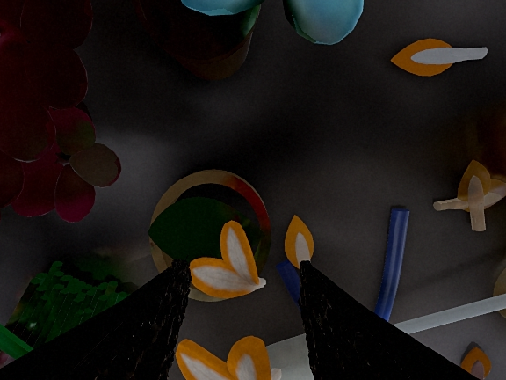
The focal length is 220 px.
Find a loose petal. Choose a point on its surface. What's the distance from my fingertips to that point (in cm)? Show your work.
Where the fingertips would meet: at (243, 273), depth ≈ 9.5 cm
Loose petal: at (423, 51), depth ≈ 12.8 cm
Ahead = object depth − fingertip depth = 12.8 − 9.5 = 3.3 cm
Right of the fingertips ≈ 10.6 cm
Down from the fingertips ≈ -11.9 cm
Distance = √(ahead² + right² + down²) = √(3.3² + 10.6² + (-11.9)²) = 16.3 cm
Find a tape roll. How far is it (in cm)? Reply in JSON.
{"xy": [206, 174], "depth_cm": 13.4}
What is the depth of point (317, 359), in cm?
7.0
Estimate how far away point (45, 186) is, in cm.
7.8
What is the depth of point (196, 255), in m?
0.144
